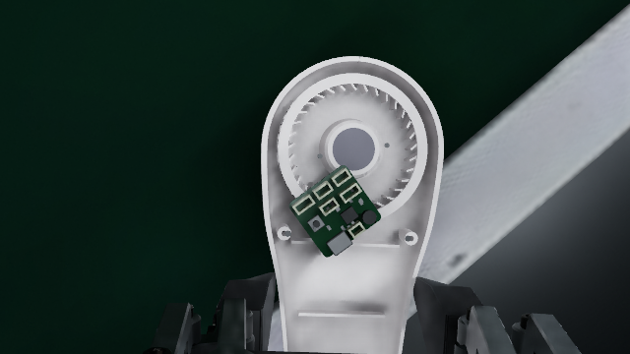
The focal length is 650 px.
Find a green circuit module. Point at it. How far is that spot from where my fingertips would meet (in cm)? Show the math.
Where the fingertips would meet: pixel (344, 282), depth ≈ 23.3 cm
Green circuit module: pixel (330, 209), depth ≈ 21.7 cm
Ahead = object depth - fingertip depth = 21.7 - 23.3 = -1.6 cm
Right of the fingertips ≈ -0.5 cm
Down from the fingertips ≈ -2.7 cm
Total distance = sqrt(ahead^2 + right^2 + down^2) = sqrt((-1.6)^2 + (-0.5)^2 + (-2.7)^2) = 3.2 cm
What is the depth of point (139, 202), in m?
0.272
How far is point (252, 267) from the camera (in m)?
0.272
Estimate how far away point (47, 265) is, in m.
0.271
